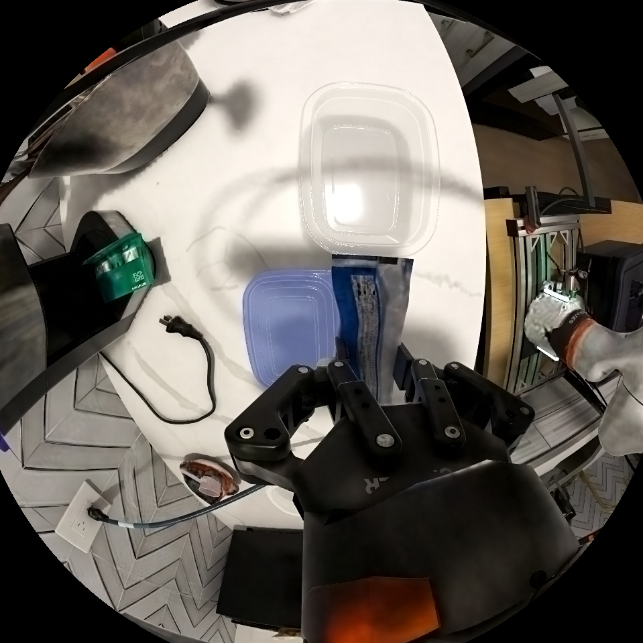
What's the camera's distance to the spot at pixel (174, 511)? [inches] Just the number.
14.9

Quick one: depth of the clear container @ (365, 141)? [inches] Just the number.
7.9

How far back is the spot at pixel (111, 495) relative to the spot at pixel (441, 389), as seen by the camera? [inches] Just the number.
5.5

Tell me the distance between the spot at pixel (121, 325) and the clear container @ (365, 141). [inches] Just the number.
14.7

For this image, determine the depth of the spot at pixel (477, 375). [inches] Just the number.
4.2

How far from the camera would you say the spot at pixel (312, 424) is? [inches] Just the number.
13.4

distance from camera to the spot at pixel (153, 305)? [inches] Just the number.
10.7

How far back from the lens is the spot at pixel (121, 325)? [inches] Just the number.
9.6

